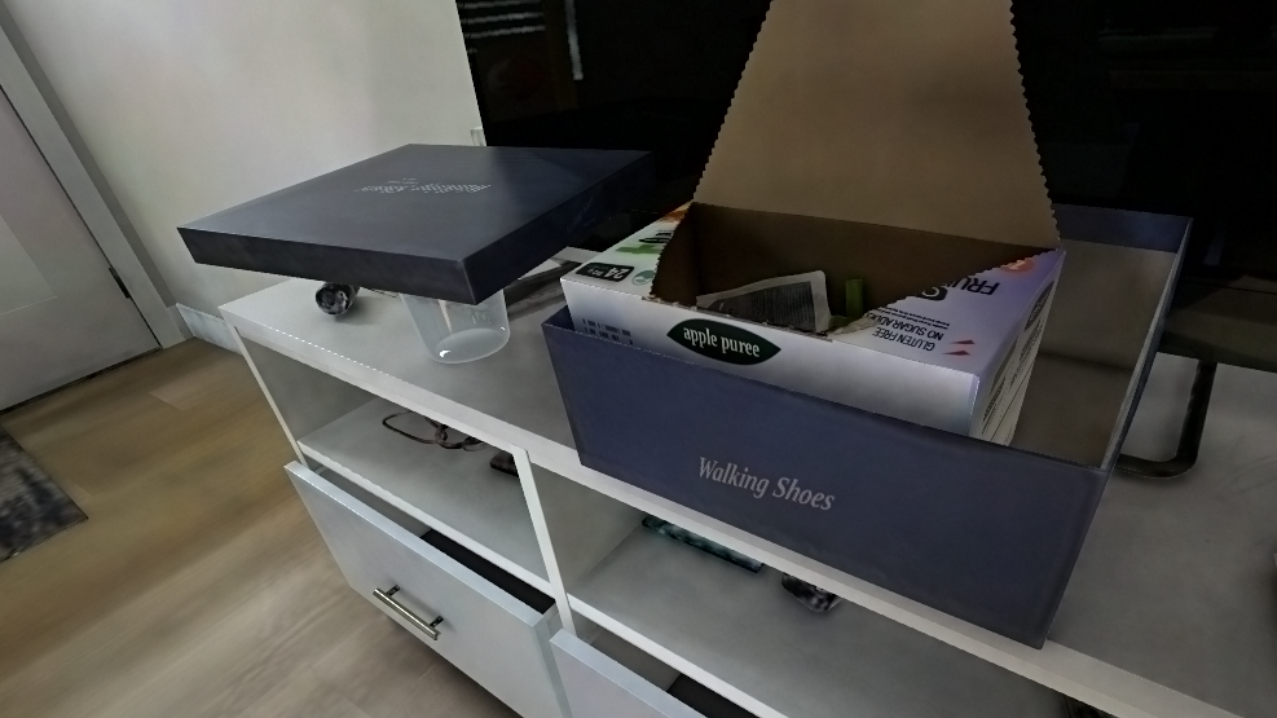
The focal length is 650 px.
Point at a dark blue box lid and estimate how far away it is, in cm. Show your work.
Location: (362, 212)
Edge pixels: (204, 217), (594, 228)
Apparent span = √((594 - 204)² + (228 - 217)²) = 390 px
Actual span ≈ 33.6 cm
Depth = focal length × actual span / apparent span = 650 × 33.6 / 390 = 56.0 cm
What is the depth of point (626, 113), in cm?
61.1
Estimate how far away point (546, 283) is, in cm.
74.8
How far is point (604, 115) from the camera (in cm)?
62.7
